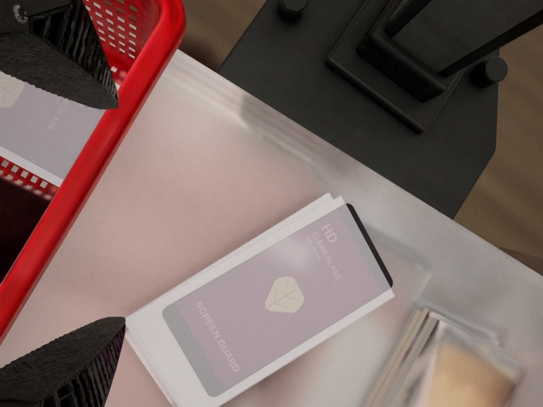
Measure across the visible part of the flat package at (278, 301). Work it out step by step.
Physical size ≈ 17.5 cm
Endpoints: (159, 370), (370, 249)
Size in the image = sqrt((370 - 159)^2 + (370 - 249)^2) = 243 px
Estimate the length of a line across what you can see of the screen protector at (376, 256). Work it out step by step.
Physical size ≈ 7.1 cm
Endpoints: (348, 203), (392, 285)
Size in the image = sqrt((392 - 348)^2 + (285 - 203)^2) = 93 px
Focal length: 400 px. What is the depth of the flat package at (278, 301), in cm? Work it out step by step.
Depth = focal length * physical size / size in the image = 400 * 17.5 / 243 = 28.8 cm
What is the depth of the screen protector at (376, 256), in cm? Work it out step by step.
Depth = focal length * physical size / size in the image = 400 * 7.1 / 93 = 30.5 cm
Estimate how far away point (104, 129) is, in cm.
21.1
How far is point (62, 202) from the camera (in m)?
0.207
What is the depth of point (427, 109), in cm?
80.1
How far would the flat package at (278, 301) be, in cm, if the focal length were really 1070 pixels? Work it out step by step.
Depth = focal length * physical size / size in the image = 1070 * 17.5 / 243 = 77.1 cm
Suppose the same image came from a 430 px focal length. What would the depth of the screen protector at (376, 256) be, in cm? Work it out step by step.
Depth = focal length * physical size / size in the image = 430 * 7.1 / 93 = 32.8 cm
